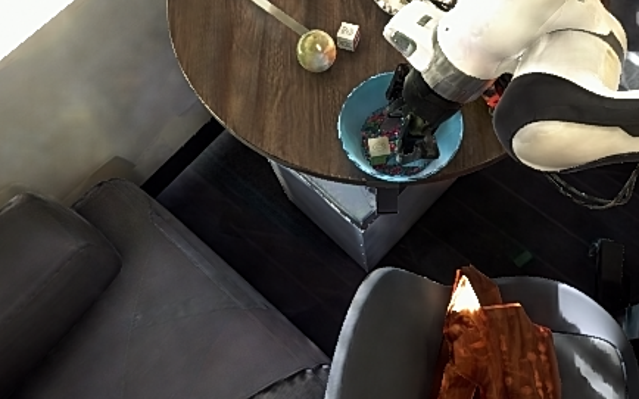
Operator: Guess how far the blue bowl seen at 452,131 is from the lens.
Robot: About 0.73 m.
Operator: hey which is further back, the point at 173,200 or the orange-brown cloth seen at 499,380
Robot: The point at 173,200.
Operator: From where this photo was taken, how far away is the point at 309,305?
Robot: About 1.75 m.
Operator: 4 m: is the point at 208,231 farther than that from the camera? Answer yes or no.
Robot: No.
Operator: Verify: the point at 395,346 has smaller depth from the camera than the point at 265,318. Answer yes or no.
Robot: Yes.
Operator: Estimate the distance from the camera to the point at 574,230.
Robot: About 1.72 m.
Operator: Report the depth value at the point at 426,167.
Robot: About 0.76 m.
